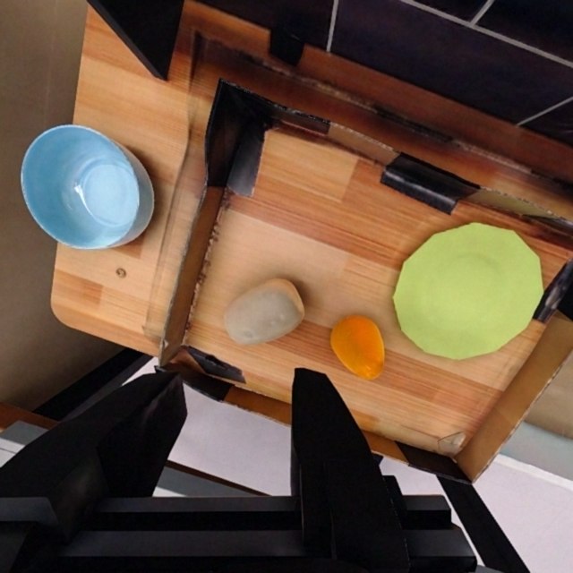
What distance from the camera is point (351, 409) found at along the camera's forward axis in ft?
0.681

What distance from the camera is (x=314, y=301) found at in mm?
188

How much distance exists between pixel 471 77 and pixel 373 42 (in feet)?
0.182

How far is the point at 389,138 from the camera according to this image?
0.527 feet

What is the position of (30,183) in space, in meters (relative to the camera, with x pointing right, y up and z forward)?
(-0.159, 0.064, 0.155)

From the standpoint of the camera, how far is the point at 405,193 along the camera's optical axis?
167 millimetres

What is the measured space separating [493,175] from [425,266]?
7.0 cm

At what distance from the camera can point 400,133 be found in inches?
6.29

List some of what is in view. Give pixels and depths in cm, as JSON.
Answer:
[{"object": "beige potato", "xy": [252, 311], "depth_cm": 15.3}, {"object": "green plate", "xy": [486, 294], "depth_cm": 17.7}, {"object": "cardboard fence", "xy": [227, 116], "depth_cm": 15.0}, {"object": "blue bowl", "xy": [59, 166], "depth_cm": 16.5}]

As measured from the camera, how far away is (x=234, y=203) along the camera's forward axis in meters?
0.176

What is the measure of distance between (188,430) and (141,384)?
0.974 metres

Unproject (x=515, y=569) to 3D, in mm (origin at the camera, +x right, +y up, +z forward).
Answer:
(293, -363, 318)

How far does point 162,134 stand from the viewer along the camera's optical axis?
6.63 inches

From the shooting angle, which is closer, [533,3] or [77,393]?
[533,3]

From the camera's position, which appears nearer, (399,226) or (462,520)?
(399,226)

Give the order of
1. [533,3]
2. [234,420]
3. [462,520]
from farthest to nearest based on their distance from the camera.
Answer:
1. [234,420]
2. [462,520]
3. [533,3]

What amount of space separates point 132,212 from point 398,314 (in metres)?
0.204

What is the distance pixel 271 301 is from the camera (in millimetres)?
152
